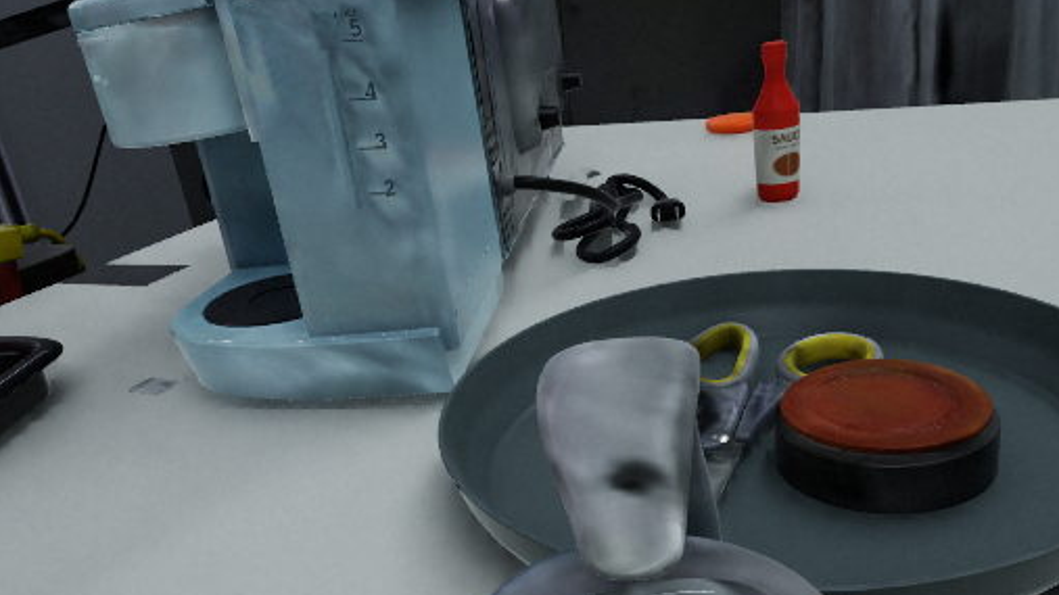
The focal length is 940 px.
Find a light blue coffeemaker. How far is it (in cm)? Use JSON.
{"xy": [377, 161], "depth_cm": 41.2}
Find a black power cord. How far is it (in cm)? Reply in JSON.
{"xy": [621, 205], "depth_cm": 67.7}
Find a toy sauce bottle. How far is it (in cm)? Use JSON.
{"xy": [775, 157], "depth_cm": 66.1}
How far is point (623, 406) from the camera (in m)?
0.145
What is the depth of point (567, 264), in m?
0.626
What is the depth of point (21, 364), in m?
0.519
